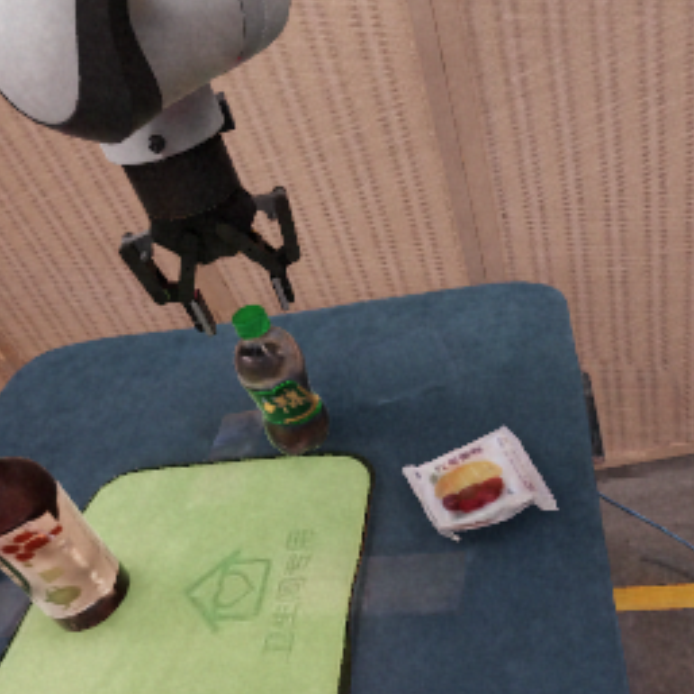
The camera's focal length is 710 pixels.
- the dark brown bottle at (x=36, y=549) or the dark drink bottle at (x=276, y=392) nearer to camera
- The dark brown bottle.
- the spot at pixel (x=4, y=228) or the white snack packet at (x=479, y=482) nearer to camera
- The white snack packet at (x=479, y=482).
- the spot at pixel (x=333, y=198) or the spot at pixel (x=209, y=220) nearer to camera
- The spot at pixel (x=209, y=220).
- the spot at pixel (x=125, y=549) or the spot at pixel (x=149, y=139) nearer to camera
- The spot at pixel (x=149, y=139).
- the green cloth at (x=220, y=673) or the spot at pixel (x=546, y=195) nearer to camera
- The green cloth at (x=220, y=673).
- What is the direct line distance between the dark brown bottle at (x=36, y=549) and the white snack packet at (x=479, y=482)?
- 341 millimetres.
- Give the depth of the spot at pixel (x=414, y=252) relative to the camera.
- 1166 millimetres.
